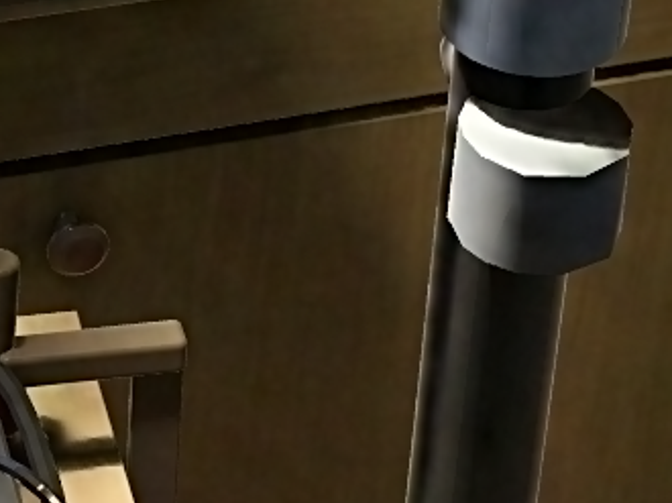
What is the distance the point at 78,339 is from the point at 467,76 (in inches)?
19.08

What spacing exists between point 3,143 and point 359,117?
0.600 feet

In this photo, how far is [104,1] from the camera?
175.9cm

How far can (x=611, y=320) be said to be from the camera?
2.048 m

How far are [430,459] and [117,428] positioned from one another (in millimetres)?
872

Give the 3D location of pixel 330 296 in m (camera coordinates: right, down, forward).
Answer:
(-0.003, 0.023, 1.967)

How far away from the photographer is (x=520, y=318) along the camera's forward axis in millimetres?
1075

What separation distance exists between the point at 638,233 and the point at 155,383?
1.820 feet

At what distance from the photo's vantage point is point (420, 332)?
200.5 centimetres

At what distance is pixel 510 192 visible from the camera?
3.323ft

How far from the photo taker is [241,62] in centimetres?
185.0

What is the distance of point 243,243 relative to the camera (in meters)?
1.924

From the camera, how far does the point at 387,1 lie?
1.858m

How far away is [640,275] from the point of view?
203.4 cm

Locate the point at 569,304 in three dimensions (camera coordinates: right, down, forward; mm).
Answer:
(121, 27, 2030)

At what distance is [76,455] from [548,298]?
49.5 cm

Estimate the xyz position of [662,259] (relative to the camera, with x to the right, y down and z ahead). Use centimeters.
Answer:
(17.0, 0.4, 203.3)

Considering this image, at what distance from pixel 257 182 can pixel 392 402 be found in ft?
0.601
